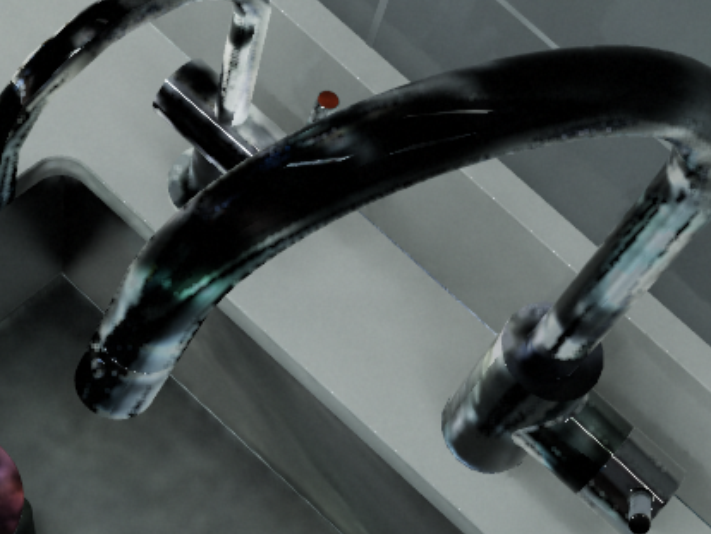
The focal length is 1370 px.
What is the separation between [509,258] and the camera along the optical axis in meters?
0.723

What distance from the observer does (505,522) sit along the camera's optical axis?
28.80 inches

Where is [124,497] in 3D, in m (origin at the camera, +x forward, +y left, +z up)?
(0.875, 0.140, -0.141)

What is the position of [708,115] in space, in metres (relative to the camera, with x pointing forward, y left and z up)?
(0.423, -0.111, 0.048)

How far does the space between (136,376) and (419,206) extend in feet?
1.053

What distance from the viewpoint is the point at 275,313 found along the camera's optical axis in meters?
0.762

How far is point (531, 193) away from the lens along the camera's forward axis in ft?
2.309

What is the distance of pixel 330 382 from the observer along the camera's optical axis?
750mm

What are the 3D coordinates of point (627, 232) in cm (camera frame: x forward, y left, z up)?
(54.1, -10.8, 1.4)

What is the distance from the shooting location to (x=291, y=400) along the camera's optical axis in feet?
2.642

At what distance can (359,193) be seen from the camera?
385 mm

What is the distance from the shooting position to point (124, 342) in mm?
442

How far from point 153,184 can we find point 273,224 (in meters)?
0.405

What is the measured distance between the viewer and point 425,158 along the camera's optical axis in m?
0.381
